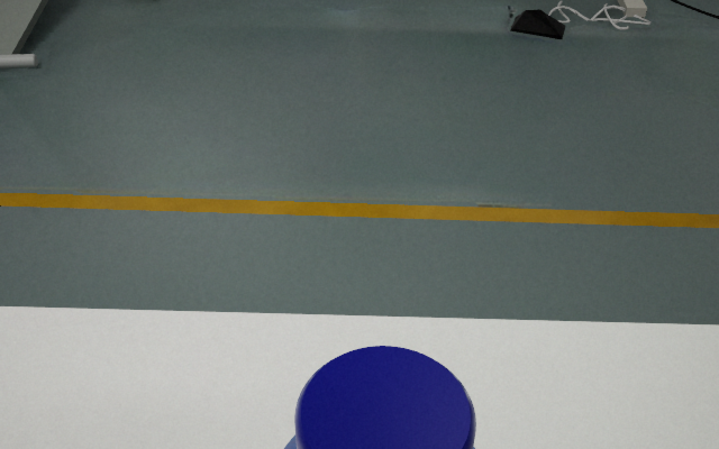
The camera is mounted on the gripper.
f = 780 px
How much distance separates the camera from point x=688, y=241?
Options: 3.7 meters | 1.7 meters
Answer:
1.7 meters
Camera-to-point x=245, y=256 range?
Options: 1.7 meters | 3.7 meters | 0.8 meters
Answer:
1.7 meters
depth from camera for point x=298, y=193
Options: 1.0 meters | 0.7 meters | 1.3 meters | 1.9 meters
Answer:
1.9 meters
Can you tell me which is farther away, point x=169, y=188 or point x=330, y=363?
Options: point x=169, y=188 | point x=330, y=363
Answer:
point x=169, y=188
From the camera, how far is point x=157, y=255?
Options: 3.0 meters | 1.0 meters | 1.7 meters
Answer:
1.7 meters
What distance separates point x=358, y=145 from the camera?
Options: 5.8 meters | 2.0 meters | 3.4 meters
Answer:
2.0 meters
